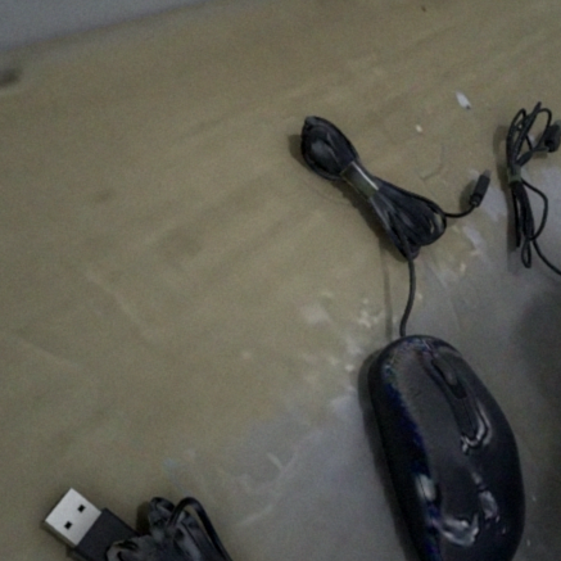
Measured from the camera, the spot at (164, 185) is 0.264 meters away.
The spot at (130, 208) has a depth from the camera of 0.251 meters.
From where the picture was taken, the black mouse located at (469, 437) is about 0.256 meters away.
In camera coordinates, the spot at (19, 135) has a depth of 0.237 meters.
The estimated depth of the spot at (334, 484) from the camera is 0.252 meters.
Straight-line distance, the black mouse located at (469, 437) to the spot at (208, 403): 0.108 meters.
